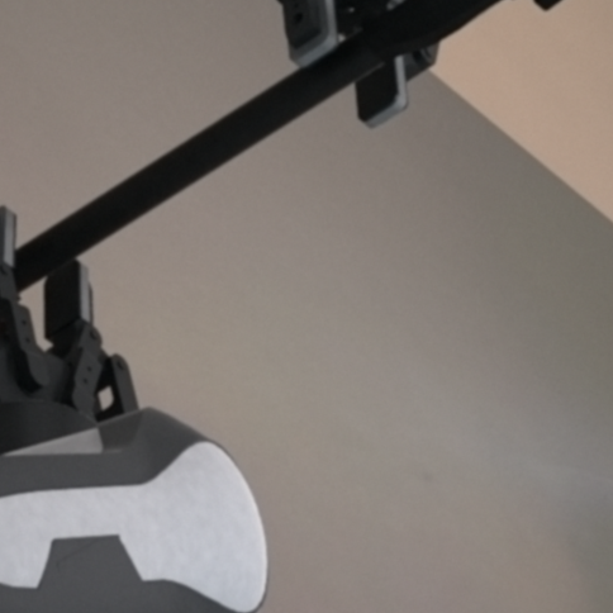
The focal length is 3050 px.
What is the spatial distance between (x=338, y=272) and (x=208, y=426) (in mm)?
405

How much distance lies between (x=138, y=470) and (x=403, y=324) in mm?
2064

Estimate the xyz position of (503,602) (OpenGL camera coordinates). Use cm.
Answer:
(19.3, -29.0, -299.8)

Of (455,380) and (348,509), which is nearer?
(348,509)

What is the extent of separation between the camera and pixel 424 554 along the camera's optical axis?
9.552ft

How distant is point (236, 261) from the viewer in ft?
9.469

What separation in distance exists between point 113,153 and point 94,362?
1458 mm

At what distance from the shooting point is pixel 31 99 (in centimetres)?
271.6

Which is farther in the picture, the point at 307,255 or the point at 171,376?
the point at 307,255

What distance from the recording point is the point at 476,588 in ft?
9.730

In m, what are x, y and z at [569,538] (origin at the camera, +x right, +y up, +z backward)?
(0.275, -0.243, -3.195)

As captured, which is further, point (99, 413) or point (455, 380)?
point (455, 380)

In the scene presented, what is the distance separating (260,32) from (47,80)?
18.42 inches

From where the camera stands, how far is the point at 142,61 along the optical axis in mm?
2928

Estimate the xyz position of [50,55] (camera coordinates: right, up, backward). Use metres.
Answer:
(-0.234, 0.230, -2.784)

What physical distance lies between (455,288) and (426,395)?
0.721ft

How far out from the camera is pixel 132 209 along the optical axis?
1349 millimetres

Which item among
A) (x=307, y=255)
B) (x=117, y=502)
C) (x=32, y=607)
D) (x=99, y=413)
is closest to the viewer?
(x=32, y=607)

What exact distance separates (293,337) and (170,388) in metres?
0.262

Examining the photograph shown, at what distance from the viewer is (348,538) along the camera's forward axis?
2803 millimetres

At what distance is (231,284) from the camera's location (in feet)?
9.369

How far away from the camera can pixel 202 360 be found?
8.990 feet

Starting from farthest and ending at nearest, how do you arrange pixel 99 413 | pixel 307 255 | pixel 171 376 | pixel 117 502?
1. pixel 307 255
2. pixel 171 376
3. pixel 99 413
4. pixel 117 502
